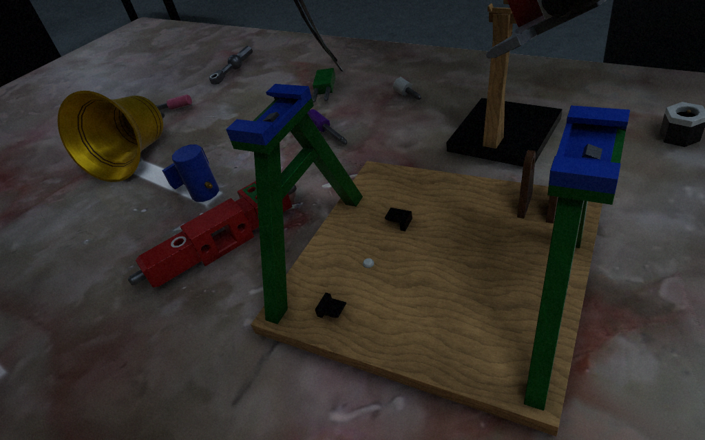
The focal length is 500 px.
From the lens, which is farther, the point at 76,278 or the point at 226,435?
the point at 76,278

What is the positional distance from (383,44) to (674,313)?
477mm

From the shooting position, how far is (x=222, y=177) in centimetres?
48.6

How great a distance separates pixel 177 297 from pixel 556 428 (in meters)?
0.27

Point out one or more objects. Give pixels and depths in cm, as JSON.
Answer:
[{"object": "headstock", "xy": [191, 237], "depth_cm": 37.7}, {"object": "clapper", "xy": [235, 62], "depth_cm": 65.8}, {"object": "nut", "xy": [677, 122], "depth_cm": 39.1}, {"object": "bearing", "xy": [185, 161], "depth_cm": 43.0}, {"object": "bell", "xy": [91, 116], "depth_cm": 51.7}, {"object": "stand", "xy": [500, 120], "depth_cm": 41.4}]

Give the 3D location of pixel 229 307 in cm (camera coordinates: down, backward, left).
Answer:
(6.3, -35.9, 8.8)

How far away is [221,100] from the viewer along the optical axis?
61.0cm

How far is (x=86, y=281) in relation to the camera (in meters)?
0.41

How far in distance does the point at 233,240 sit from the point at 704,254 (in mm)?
332

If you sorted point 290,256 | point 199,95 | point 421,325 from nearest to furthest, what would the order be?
point 421,325, point 290,256, point 199,95

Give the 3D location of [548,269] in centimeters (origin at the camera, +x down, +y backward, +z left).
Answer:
(2.3, -22.8, -8.9)

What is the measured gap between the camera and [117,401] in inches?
12.49

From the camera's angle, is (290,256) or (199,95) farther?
(199,95)

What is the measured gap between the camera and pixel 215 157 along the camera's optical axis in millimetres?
514

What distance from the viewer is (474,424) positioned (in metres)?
0.27

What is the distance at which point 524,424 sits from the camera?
0.26 m

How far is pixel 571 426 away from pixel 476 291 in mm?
92

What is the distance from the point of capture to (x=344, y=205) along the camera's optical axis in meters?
0.40
